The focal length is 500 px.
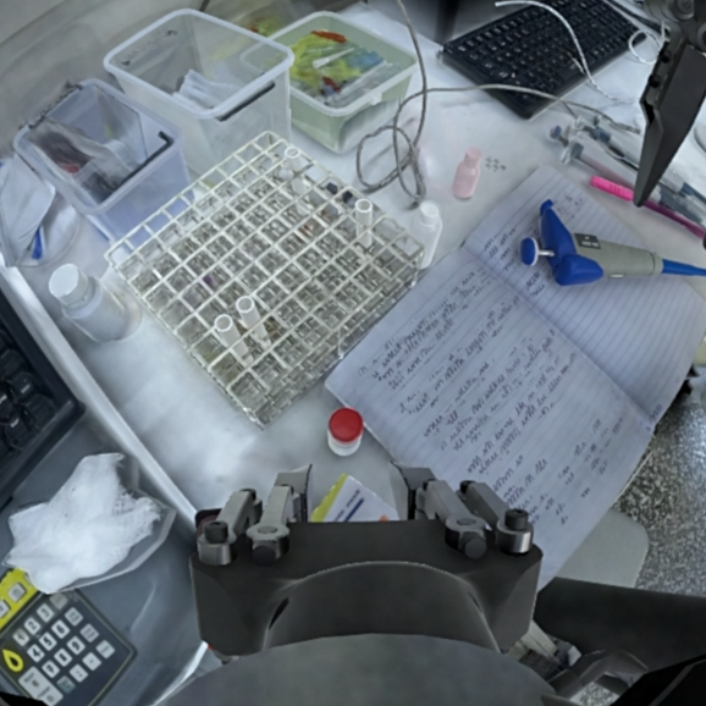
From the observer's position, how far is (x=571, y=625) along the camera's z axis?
0.525 metres

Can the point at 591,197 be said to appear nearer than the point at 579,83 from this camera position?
Yes

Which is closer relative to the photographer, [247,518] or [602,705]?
[247,518]

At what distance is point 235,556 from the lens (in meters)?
0.115

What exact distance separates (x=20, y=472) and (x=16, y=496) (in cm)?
2.2

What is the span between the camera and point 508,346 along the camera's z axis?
0.373 meters

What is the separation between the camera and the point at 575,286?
40.2 cm

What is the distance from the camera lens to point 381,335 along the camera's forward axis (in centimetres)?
37.5

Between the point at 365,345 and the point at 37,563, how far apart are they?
0.269 m

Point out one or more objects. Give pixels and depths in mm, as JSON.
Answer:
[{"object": "cream test tube rack", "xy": [315, 259], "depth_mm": 413}, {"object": "white gauze", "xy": [82, 541], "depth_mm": 230}]

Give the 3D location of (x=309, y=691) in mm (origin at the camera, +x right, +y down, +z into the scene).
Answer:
(-3, 31, 38)

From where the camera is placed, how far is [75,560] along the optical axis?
22.8 cm

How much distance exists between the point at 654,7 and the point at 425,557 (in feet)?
0.595

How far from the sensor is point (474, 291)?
0.390 metres

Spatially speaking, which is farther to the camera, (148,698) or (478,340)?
(478,340)

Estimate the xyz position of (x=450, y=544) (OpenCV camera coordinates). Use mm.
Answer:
(26, 49, 122)

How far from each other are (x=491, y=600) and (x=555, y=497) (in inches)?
10.42

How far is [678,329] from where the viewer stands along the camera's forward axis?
0.401m
